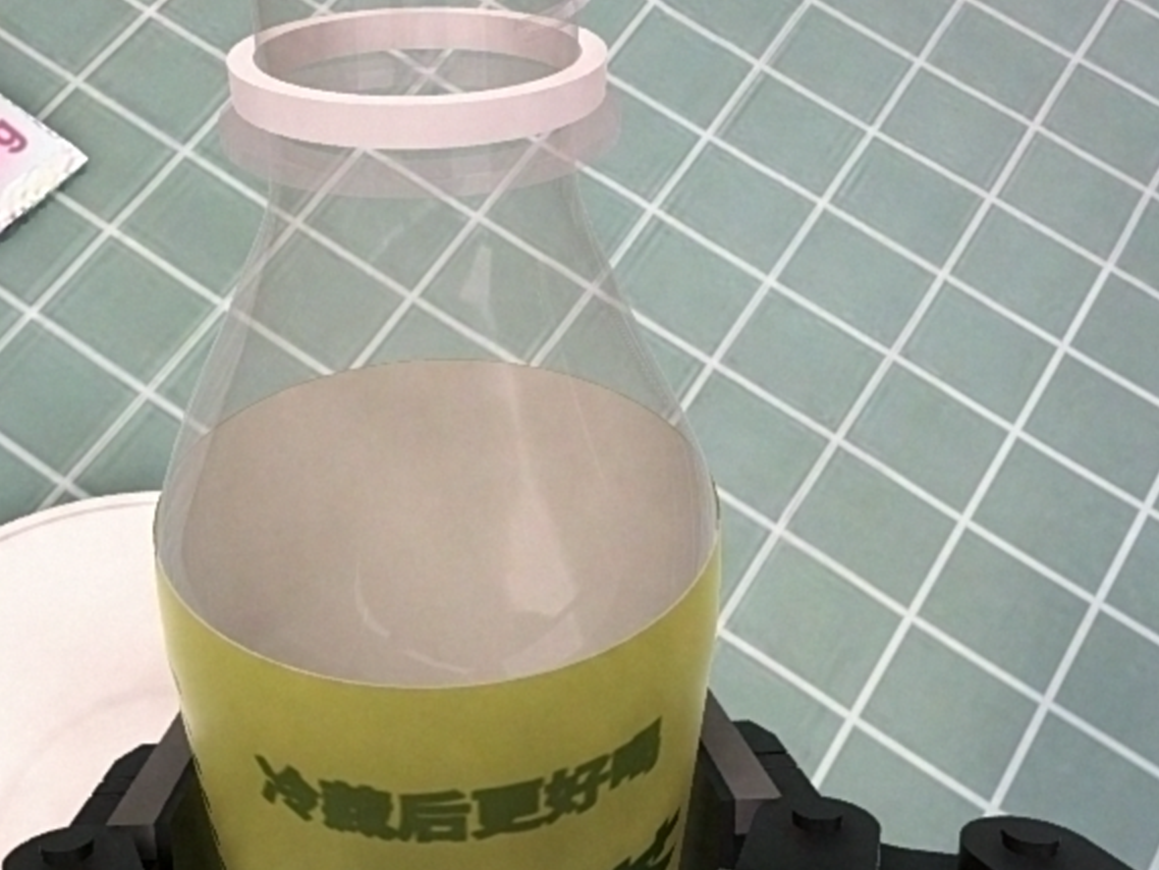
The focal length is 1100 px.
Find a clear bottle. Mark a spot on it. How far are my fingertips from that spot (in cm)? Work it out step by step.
Where the fingertips would meet: at (448, 770), depth ~ 15.1 cm
Clear bottle: at (383, 502), depth ~ 8.7 cm
Forward = object depth - fingertip depth = 8.7 - 15.1 = -6.4 cm
Right of the fingertips ~ -0.3 cm
Down from the fingertips ~ -3.3 cm
Total distance = sqrt(forward**2 + right**2 + down**2) = sqrt((-6.4)**2 + (-0.3)**2 + (-3.3)**2) = 7.2 cm
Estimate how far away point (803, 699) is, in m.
0.33
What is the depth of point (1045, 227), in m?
0.39
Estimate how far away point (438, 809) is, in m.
0.10
